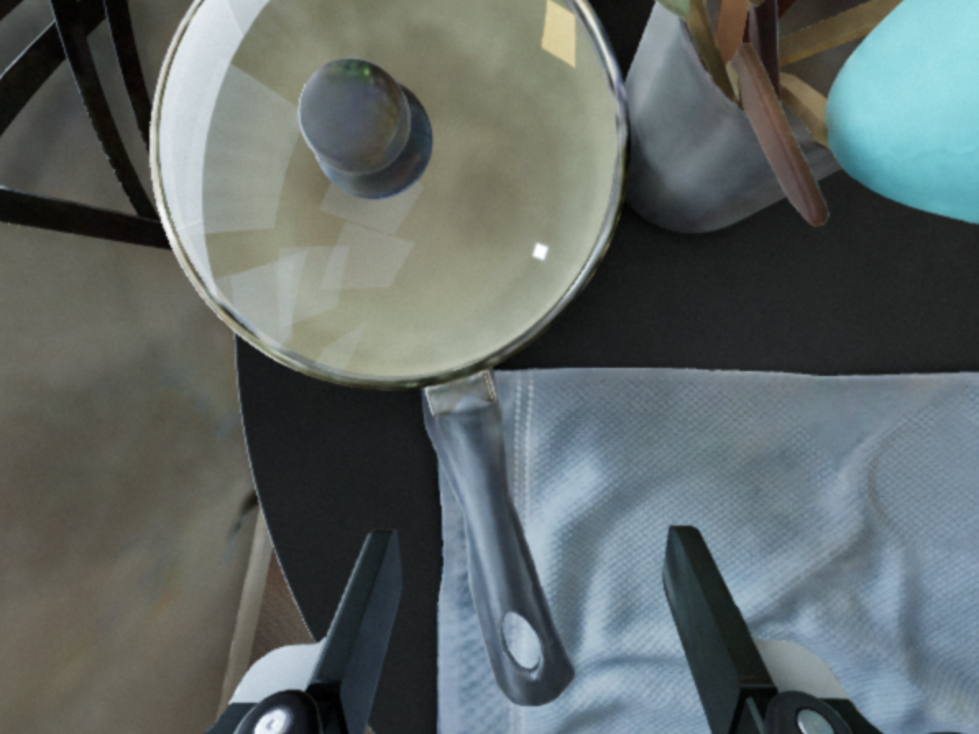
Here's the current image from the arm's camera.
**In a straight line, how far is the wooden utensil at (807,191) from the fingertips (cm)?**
About 11.6 cm.

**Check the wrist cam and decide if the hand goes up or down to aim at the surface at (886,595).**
Camera frame says down.

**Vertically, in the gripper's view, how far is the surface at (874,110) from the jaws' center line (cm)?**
You need 10.7 cm up.

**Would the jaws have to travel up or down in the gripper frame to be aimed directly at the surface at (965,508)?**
To aim directly at the surface at (965,508), the end effector must shift, in its own frame, down.

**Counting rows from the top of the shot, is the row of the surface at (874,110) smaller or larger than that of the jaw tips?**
The row number is smaller for the surface at (874,110).

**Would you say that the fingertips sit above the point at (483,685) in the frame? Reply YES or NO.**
YES.

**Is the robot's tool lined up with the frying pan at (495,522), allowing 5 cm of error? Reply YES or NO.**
NO

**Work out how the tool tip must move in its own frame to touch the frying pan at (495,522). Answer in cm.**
It's 1.7 cm left, 9.1 cm down and 10.0 cm forward.

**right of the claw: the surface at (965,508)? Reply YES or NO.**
YES

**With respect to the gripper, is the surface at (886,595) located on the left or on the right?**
That's right.

